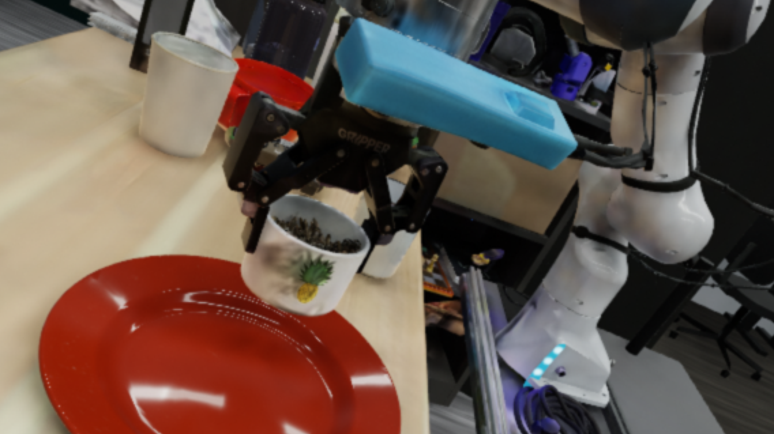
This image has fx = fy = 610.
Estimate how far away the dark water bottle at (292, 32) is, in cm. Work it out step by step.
Real span ~ 9.1 cm
Opposite edges: (261, 21), (318, 42)
Span in pixels = sqrt((318 - 261)**2 + (42 - 21)**2) = 61 px
Depth = focal length * real span / span in pixels = 610 * 9.1 / 61 = 91.0 cm
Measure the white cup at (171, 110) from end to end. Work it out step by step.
Real span ~ 14.6 cm
Opposite edges: (156, 149), (199, 40)
Span in pixels = sqrt((199 - 156)**2 + (149 - 40)**2) = 117 px
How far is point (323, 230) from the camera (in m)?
0.469
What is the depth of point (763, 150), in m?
1.662
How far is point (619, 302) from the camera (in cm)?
192.9
